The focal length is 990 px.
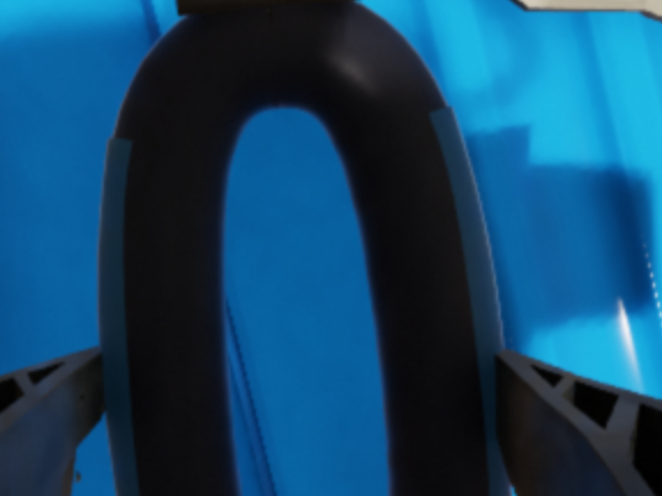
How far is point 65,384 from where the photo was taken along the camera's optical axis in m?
0.10

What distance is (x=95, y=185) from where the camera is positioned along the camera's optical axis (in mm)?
189

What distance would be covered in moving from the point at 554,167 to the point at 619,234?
0.02 m

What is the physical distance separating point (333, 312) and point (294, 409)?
0.064ft

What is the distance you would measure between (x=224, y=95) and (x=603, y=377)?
114mm

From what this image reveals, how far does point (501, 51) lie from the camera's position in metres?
0.19

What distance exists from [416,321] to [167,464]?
0.03m

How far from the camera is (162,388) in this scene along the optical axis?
0.359 ft

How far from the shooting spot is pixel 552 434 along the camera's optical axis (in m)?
0.09

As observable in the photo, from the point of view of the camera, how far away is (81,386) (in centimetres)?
10.5

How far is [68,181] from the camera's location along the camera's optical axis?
0.620ft

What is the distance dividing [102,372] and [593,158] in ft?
0.37

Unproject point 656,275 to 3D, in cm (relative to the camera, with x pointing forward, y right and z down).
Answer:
(18.8, 6.1, 0.5)

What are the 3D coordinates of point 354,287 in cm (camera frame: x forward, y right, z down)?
(18.5, 0.4, 0.7)

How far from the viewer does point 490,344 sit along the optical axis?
4.43 inches

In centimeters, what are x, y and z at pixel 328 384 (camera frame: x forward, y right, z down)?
(18.7, 0.0, 2.5)

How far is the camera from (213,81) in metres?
0.11

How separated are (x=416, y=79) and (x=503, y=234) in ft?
0.27
